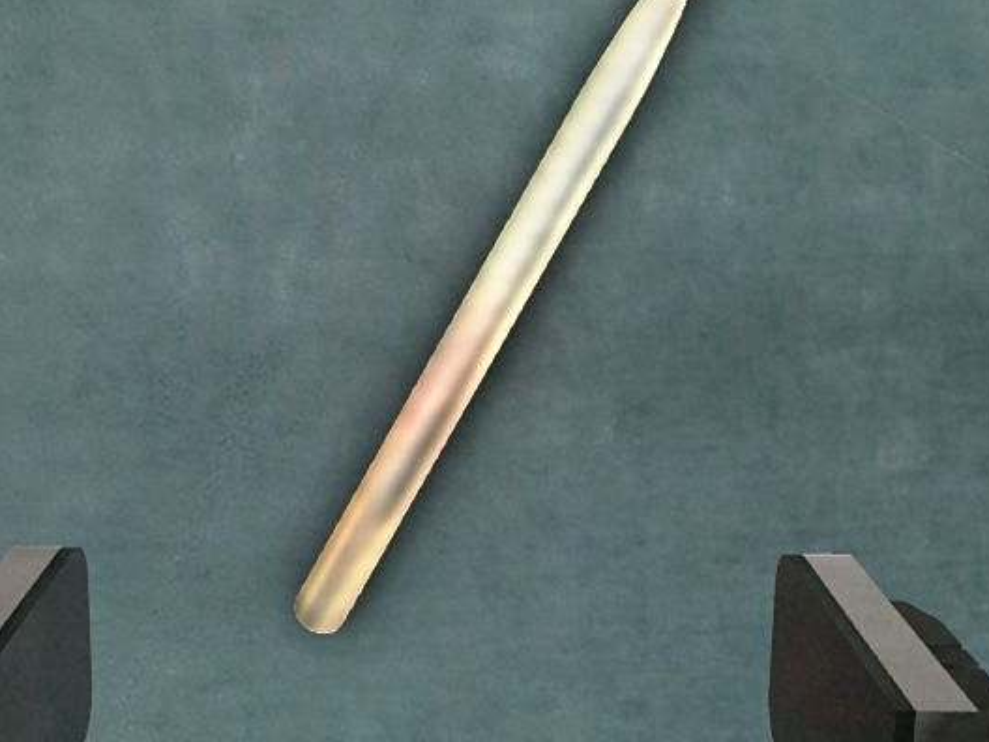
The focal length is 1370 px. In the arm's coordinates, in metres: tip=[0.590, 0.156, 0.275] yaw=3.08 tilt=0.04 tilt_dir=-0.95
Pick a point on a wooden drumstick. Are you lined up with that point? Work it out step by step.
Wooden drumstick: pixel (356, 531)
Spot straight below the gripper: (453, 273)
Gap right in the picture ≈ -0.027 m
Gap up in the picture ≈ -0.076 m
Picture right, in the arm's axes = (cos(yaw), sin(yaw)) = (cos(3.08), sin(3.08)) = (-0.998, 0.062)
Picture up, in the arm's axes = (-sin(yaw), cos(yaw)) = (-0.062, -0.998)
Move = gap right · picture right + gap up · picture up = -0.027 · (-0.998, 0.062) + (-0.076) · (-0.062, -0.998) = (0.032, 0.074) m
Goal = tip + move = (0.590, 0.156) + (0.032, 0.074) = (0.622, 0.230) m
Distance to move = √(0.032² + 0.074²) = 0.081 m
Lined up (within 0.02 m)? 0.081 ≥ 0.02, so no
